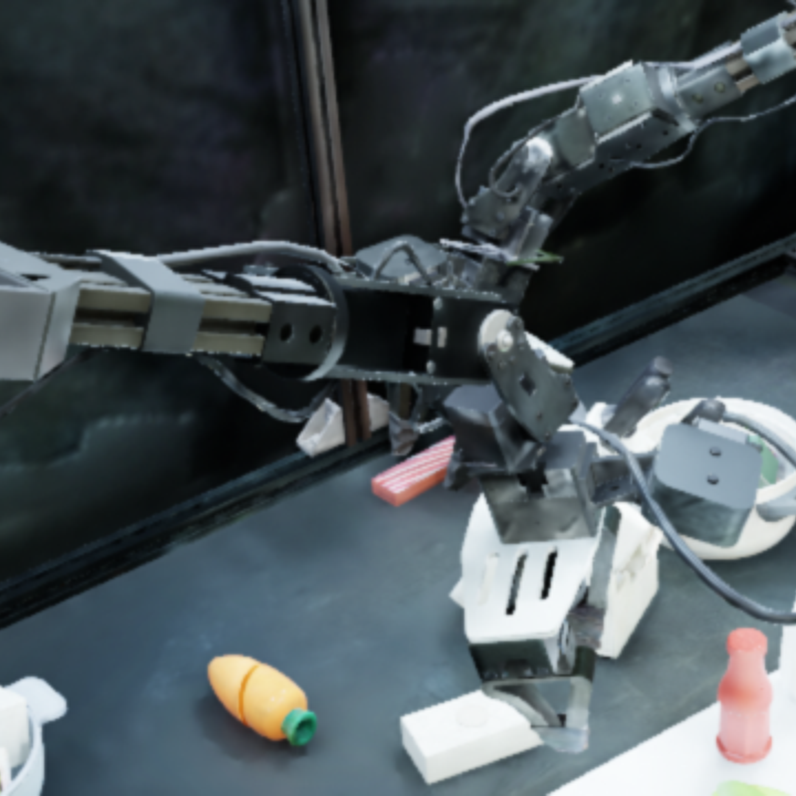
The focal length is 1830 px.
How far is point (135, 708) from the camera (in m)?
1.07
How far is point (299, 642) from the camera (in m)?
1.11
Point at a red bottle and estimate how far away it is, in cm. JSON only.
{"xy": [737, 684], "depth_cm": 97.2}
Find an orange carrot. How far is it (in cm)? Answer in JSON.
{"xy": [264, 706], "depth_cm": 102.0}
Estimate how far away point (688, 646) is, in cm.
109.2
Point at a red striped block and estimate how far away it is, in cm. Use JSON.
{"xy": [423, 474], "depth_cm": 124.4}
